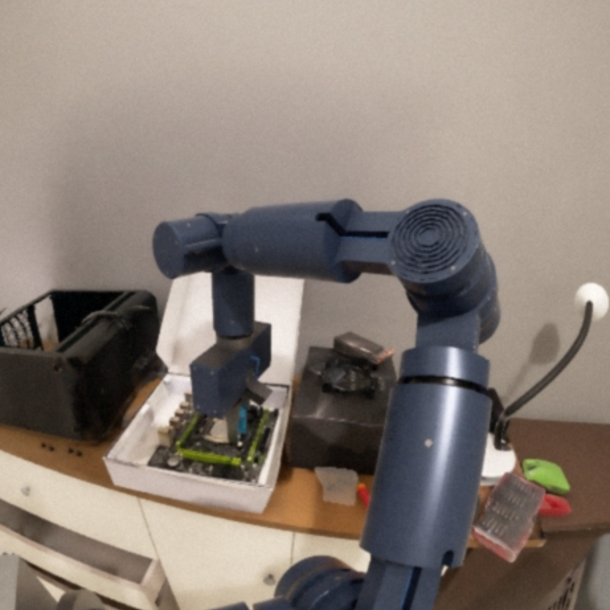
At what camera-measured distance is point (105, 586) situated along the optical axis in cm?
57.5

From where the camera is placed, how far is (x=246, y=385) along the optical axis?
530 mm

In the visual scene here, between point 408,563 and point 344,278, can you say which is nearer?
point 408,563

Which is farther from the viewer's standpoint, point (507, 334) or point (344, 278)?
point (507, 334)

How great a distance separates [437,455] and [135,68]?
0.913 meters

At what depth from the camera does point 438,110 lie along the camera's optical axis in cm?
68.2

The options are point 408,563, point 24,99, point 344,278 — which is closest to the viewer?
point 408,563

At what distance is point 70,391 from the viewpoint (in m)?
0.555

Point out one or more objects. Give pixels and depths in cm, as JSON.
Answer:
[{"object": "black ring bracket", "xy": [367, 372], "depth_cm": 67.4}, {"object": "screwdriver bit case", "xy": [506, 520], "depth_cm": 45.5}, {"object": "black pc case", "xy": [45, 398], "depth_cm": 56.2}]

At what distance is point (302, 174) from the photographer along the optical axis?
759 millimetres

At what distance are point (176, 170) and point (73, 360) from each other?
46.2cm

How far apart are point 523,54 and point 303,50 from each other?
1.502 feet

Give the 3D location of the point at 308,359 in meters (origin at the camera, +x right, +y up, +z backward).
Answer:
(0.008, -0.103, -0.732)

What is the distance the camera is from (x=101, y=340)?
2.002ft

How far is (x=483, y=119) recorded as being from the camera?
674 millimetres

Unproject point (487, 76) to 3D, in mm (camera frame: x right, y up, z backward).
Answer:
(375, 474, -640)

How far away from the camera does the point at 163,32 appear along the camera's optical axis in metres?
0.667

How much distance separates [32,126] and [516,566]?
1.747 m
